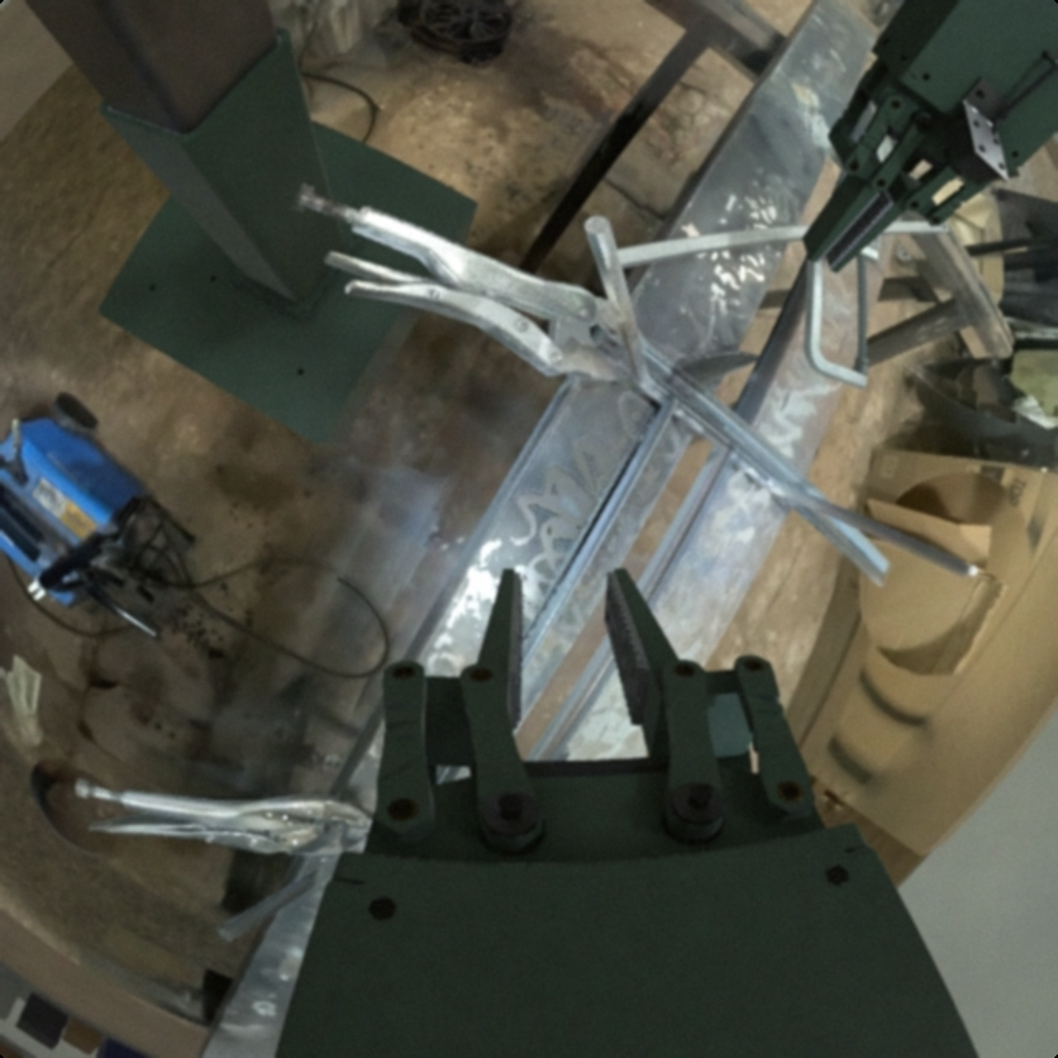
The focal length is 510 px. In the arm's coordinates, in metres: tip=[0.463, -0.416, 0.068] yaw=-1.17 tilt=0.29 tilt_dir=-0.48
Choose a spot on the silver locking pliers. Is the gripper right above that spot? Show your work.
Silver locking pliers: at (480, 283)
Spot straight below the gripper: (498, 534)
Gap right in the image ≈ -0.023 m
Gap up in the image ≈ 0.149 m
Image right, in the arm's axes = (cos(yaw), sin(yaw)) = (cos(-1.17), sin(-1.17)) = (0.390, -0.921)
Image up, in the arm's axes = (-sin(yaw), cos(yaw)) = (0.921, 0.390)
Move = gap right · image right + gap up · image up = -0.023 · (0.390, -0.921) + 0.149 · (0.921, 0.390) = (0.128, 0.079) m
Goal = tip + move = (0.463, -0.416) + (0.128, 0.079) = (0.591, -0.337) m
Distance to move = √(0.128² + 0.079²) = 0.150 m
Lined up (within 0.02 m)? 0.150 ≥ 0.02, so no
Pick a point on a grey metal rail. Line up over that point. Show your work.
Grey metal rail: at (665, 369)
Spot straight below the gripper: (498, 534)
Gap right in the image ≈ 0.119 m
Gap up in the image ≈ 0.118 m
Image right, in the arm's axes = (cos(yaw), sin(yaw)) = (cos(-1.17), sin(-1.17)) = (0.390, -0.921)
Image up, in the arm's axes = (-sin(yaw), cos(yaw)) = (0.921, 0.390)
Move = gap right · image right + gap up · image up = 0.119 · (0.390, -0.921) + 0.118 · (0.921, 0.390) = (0.155, -0.064) m
Goal = tip + move = (0.463, -0.416) + (0.155, -0.064) = (0.618, -0.480) m
Distance to move = √(0.155² + (-0.064)²) = 0.168 m
Lined up before moving (within 0.02 m)? 0.168 ≥ 0.02, so no
